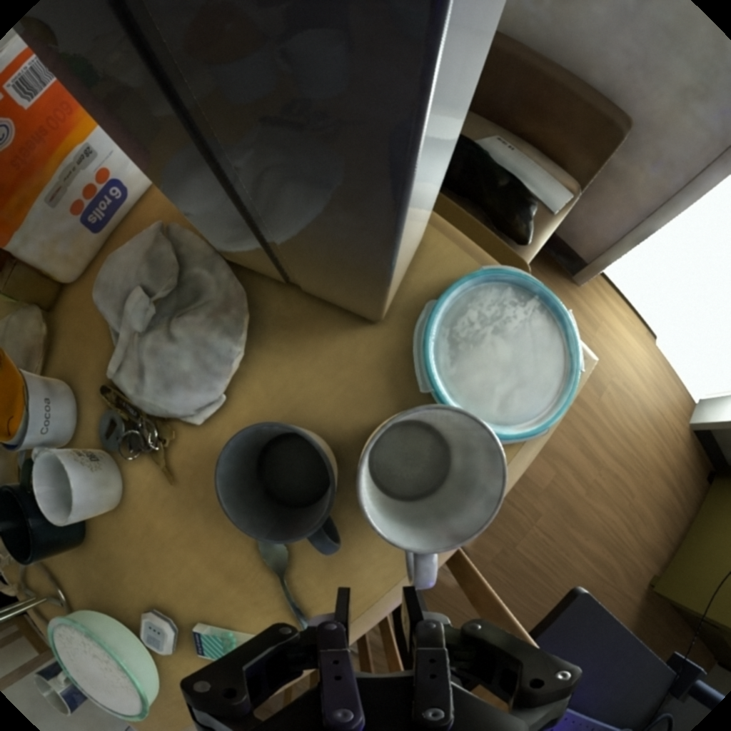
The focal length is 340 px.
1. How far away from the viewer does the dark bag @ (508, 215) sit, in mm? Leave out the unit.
602
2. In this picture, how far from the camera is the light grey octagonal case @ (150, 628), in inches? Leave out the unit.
9.6
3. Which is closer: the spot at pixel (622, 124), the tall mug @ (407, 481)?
tall mug @ (407, 481)
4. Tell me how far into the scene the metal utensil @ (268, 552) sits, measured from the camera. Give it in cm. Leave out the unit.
28.1
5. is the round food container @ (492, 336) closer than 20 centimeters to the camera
no
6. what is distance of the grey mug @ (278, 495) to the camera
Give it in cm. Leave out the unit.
28.9
